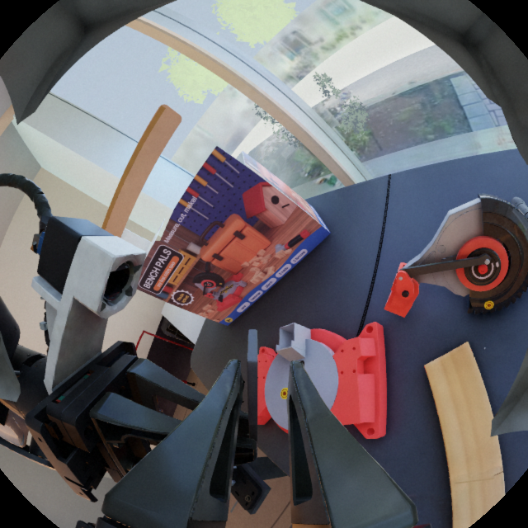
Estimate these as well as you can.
the light wooden plank near x=462, y=401 lateral displacement from the jaws: right 8.5 inches
forward fingertip travel left to the spot at x=205, y=271: 15.2 inches
the toy product box near x=236, y=239 horizontal offset from tool tip: left 2.7 inches
side offset from the jaws to the spot at x=205, y=271: left 5.7 inches
